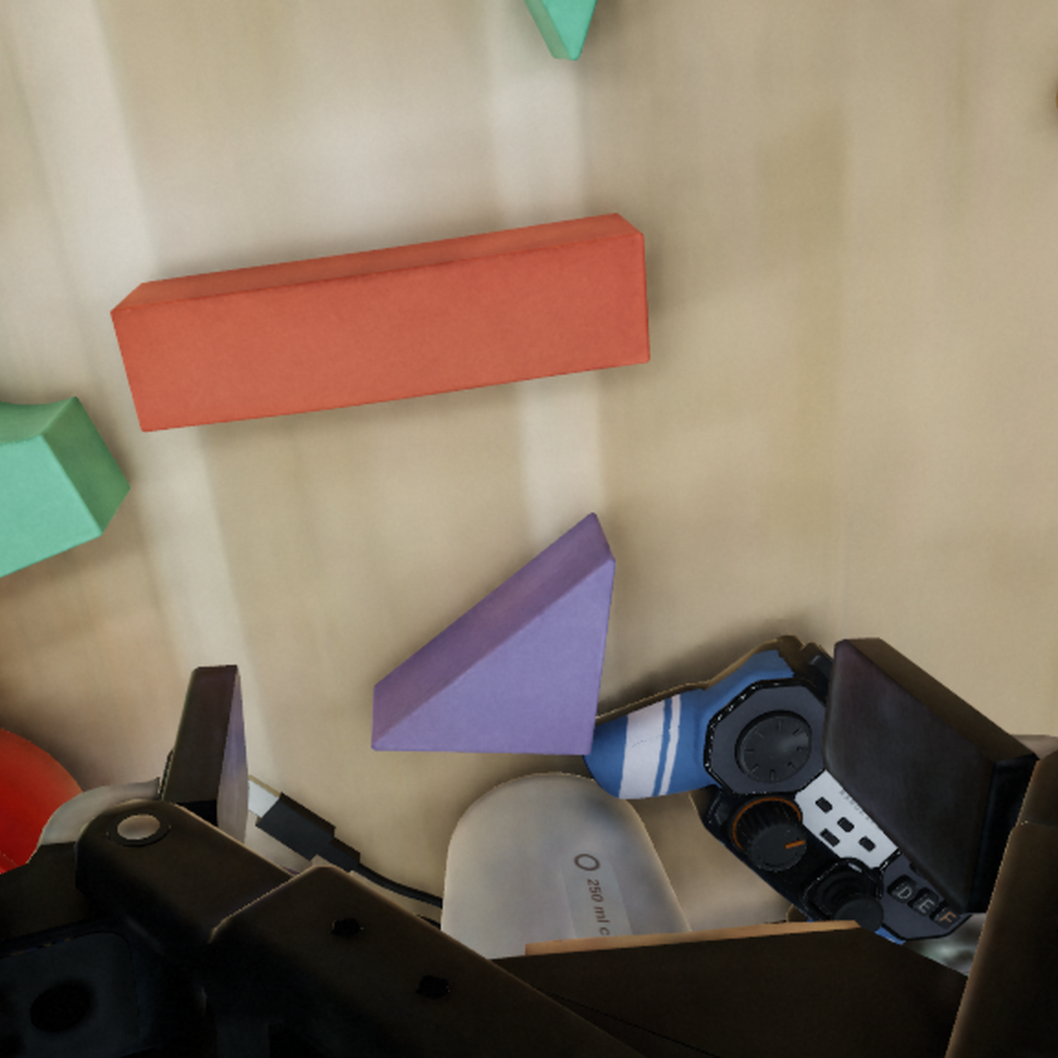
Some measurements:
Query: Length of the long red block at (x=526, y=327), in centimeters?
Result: roughly 14.8 centimeters
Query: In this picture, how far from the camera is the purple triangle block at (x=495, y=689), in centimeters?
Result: roughly 34.7 centimeters
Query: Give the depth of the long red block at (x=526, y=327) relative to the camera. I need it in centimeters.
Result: roughly 29.8 centimeters
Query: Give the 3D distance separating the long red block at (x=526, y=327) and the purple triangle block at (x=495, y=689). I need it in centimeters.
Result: roughly 12.0 centimeters
